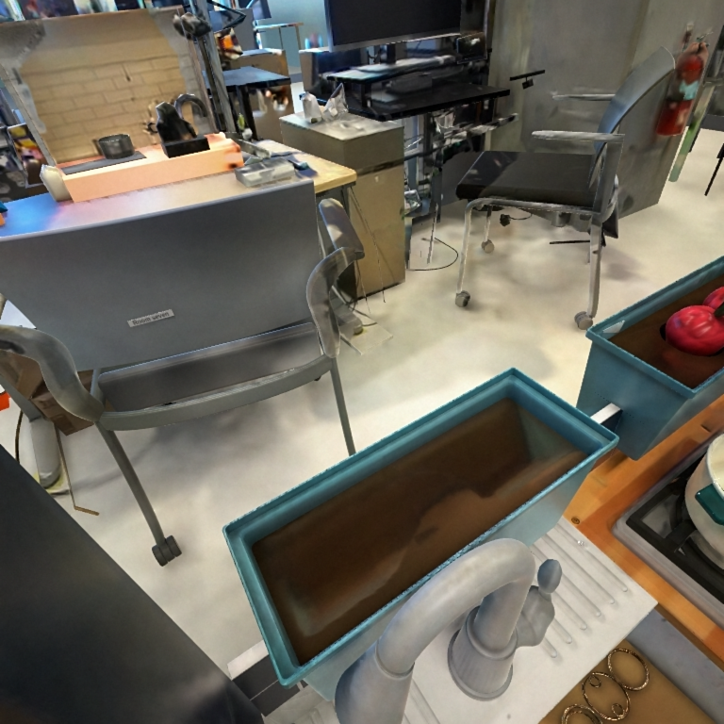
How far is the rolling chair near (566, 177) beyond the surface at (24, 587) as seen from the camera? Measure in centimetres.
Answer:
About 138 cm.
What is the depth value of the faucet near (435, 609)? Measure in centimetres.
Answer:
Somewhere near 19 cm.
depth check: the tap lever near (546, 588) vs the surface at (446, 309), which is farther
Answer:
Looks like the surface at (446, 309).
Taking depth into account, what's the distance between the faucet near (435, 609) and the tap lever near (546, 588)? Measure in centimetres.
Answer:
Estimated: 17 cm.
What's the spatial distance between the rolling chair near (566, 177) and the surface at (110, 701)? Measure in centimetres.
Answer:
That's roughly 172 cm.
